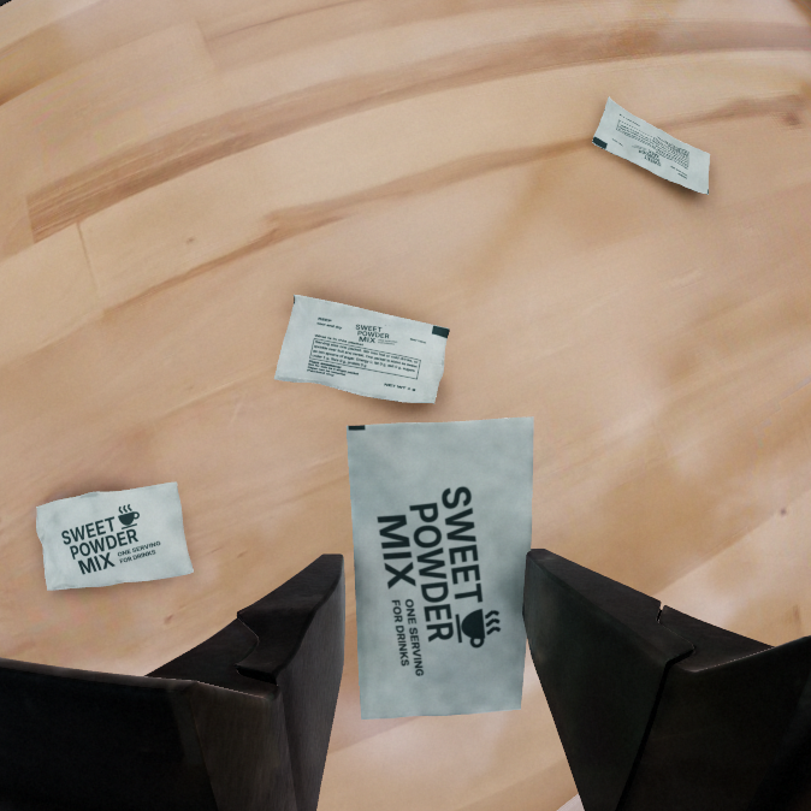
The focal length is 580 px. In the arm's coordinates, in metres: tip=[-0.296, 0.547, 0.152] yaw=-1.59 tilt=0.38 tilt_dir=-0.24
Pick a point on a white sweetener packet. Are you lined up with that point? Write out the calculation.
White sweetener packet: at (678, 157)
Going straight down, the gripper lands at: (390, 540)
Offset right in the image ≈ 0.145 m
Offset up in the image ≈ 0.170 m
Image right, in the arm's axes = (cos(yaw), sin(yaw)) = (cos(-1.59), sin(-1.59)) = (-0.019, -1.000)
Image up, in the arm's axes = (-sin(yaw), cos(yaw)) = (1.000, -0.019)
Move = offset right × image right + offset up × image up = 0.145 × (-0.019, -1.000) + 0.170 × (1.000, -0.019) = (0.167, -0.148) m
Goal = tip + move = (-0.296, 0.547) + (0.167, -0.148) = (-0.129, 0.399) m
Distance to move = √(0.167² + (-0.148)²) = 0.223 m
Lined up (within 0.02 m)? 0.223 ≥ 0.02, so no
